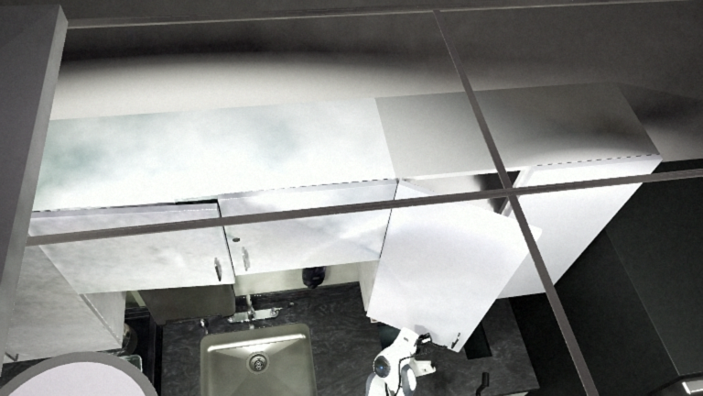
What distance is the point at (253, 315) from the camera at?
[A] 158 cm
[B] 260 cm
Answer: B
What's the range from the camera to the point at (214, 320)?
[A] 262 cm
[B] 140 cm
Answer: A
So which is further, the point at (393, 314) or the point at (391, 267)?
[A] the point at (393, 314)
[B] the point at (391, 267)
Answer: A
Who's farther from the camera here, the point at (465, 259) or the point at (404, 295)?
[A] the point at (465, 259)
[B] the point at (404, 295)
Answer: B
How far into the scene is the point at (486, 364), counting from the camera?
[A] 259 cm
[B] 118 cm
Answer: A
